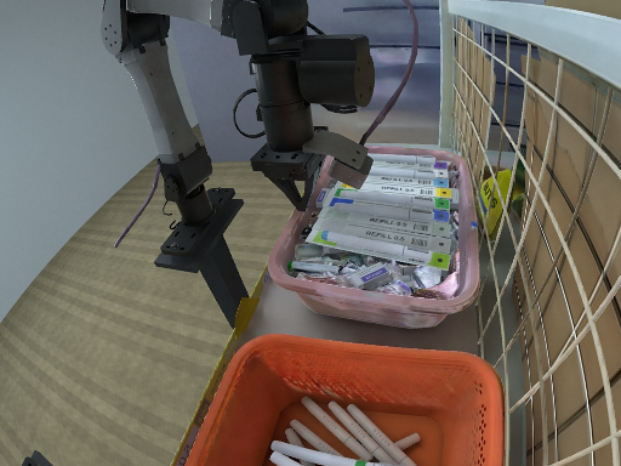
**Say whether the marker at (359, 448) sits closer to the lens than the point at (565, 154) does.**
No.

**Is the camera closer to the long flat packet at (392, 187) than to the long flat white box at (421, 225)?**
No.

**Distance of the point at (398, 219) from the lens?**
The point at (398, 219) sits about 0.428 meters away.

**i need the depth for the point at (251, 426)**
Looks like 0.283 meters.

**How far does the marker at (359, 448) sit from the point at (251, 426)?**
It's about 0.111 meters.

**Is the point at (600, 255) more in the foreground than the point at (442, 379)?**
Yes.

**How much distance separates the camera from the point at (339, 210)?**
0.452 meters or so.

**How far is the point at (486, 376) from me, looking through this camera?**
I'd say 0.235 meters.

